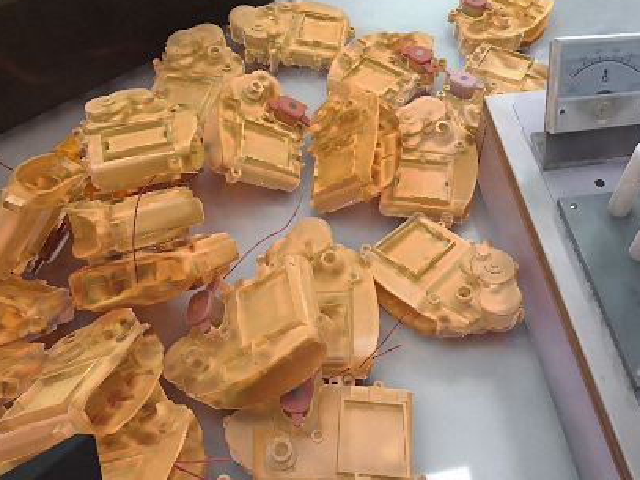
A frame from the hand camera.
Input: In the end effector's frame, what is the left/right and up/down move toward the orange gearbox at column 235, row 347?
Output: 8.2 cm to the left / 12.4 cm down
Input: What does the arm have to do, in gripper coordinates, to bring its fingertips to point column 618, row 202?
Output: 13.4 cm to the right / 6.0 cm down / 26.9 cm forward
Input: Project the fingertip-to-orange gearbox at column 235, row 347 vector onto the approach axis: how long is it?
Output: 21.7 cm
